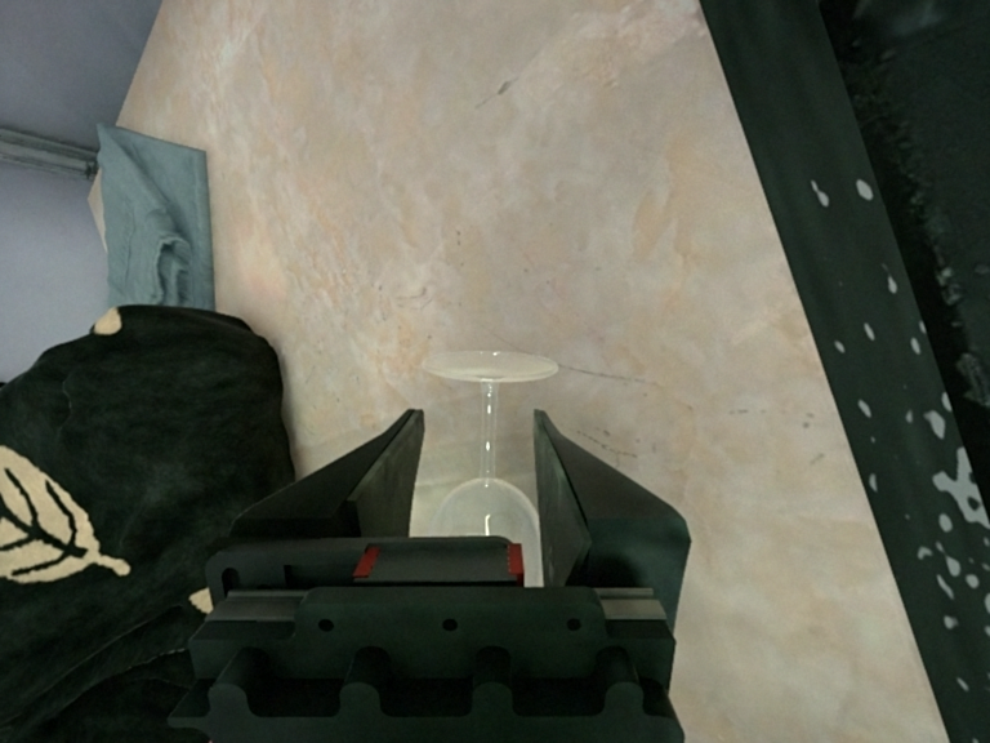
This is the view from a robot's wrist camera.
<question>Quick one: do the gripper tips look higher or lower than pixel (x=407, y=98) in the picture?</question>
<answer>lower</answer>
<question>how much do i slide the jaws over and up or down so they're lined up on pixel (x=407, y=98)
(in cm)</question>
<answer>4.6 centimeters left, then 17.8 centimeters up</answer>
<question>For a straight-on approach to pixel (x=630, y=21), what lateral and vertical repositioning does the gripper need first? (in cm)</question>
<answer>6.6 centimeters right, then 17.8 centimeters up</answer>
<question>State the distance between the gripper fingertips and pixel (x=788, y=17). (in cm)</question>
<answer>19.8 centimeters</answer>
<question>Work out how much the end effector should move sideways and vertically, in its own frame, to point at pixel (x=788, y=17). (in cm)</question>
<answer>11.4 centimeters right, then 16.2 centimeters up</answer>
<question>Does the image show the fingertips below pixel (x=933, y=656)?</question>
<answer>no</answer>
